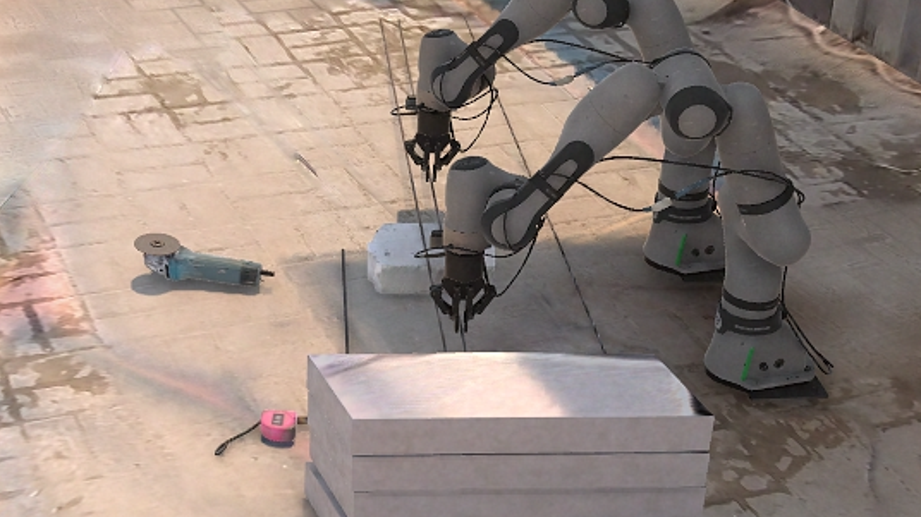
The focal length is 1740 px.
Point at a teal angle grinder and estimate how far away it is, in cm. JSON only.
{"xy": [234, 270], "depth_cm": 370.0}
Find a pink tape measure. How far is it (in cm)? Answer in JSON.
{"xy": [284, 426], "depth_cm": 323.3}
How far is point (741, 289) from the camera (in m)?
3.391
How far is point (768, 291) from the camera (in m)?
3.389
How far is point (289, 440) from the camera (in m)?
3.240
